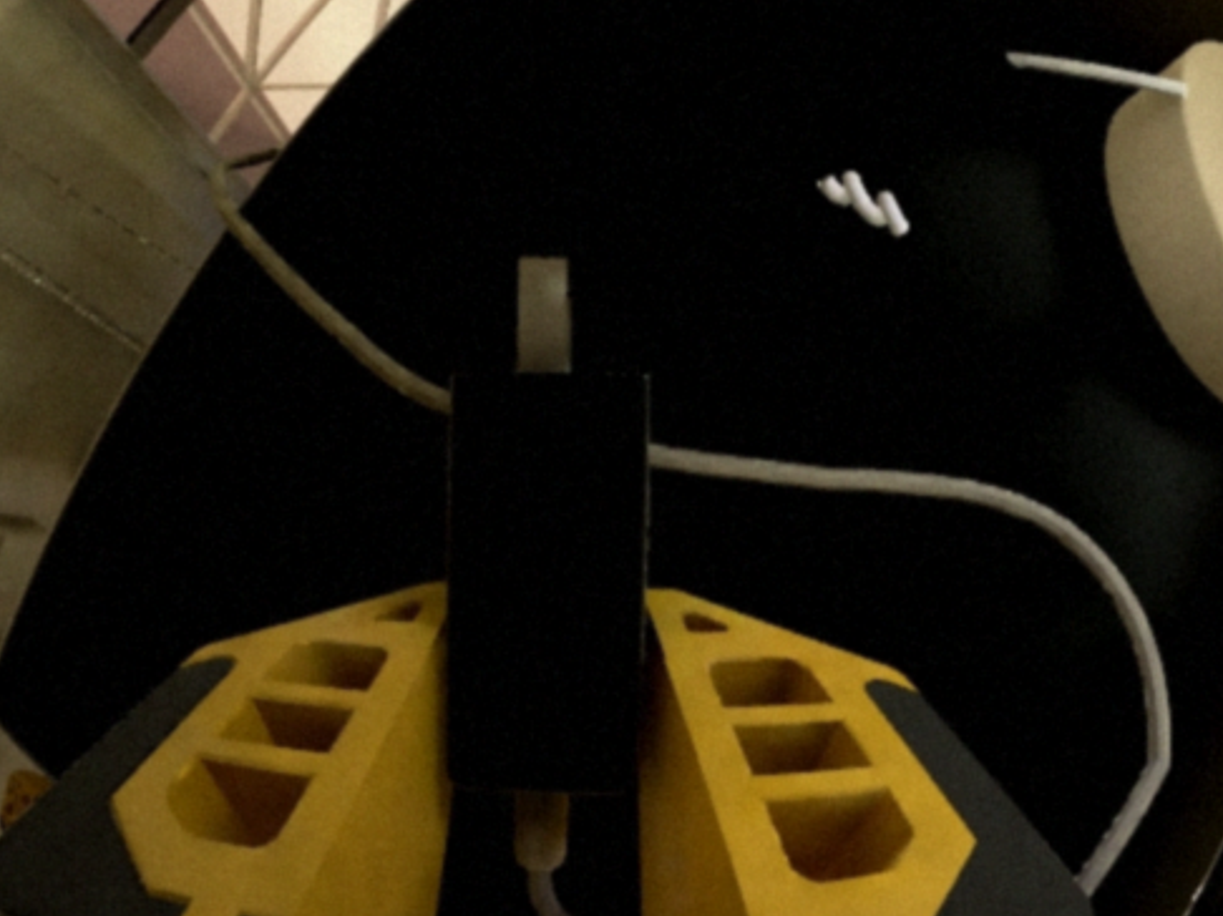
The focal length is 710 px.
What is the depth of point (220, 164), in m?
0.144
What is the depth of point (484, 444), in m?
0.077
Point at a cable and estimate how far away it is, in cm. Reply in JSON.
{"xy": [1131, 814], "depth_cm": 6.0}
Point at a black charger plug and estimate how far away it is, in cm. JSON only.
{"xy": [587, 476], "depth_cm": 7.6}
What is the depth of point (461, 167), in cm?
12.5
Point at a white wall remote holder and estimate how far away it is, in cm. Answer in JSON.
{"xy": [8, 577], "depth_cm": 41.5}
